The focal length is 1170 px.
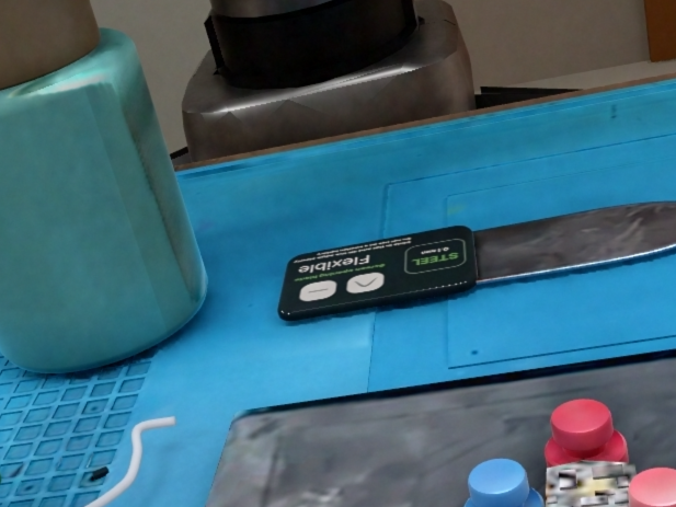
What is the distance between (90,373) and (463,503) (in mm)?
136

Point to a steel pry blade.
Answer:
[439,263]

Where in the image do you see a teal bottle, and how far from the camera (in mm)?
(87, 251), 292 mm

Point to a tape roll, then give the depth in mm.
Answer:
(43, 22), 279 mm

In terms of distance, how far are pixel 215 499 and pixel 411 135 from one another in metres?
0.212

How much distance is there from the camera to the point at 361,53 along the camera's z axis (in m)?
0.508

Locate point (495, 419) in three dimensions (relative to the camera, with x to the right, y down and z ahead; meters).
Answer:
(0.031, 0.033, 0.227)

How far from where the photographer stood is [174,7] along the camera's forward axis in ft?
7.045

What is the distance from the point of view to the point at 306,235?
356mm

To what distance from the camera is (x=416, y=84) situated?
0.500 metres

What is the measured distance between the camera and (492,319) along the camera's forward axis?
0.287 metres

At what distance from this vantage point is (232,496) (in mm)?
224

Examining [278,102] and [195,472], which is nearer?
[195,472]

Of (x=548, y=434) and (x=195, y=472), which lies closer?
(x=548, y=434)

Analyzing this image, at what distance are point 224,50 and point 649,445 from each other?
0.360 m

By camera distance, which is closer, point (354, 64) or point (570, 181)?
point (570, 181)

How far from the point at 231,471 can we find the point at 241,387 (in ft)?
0.180

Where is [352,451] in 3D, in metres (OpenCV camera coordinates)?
(0.003, 0.039, 0.228)

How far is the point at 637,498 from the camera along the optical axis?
18.0 cm

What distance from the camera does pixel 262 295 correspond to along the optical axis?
327 millimetres
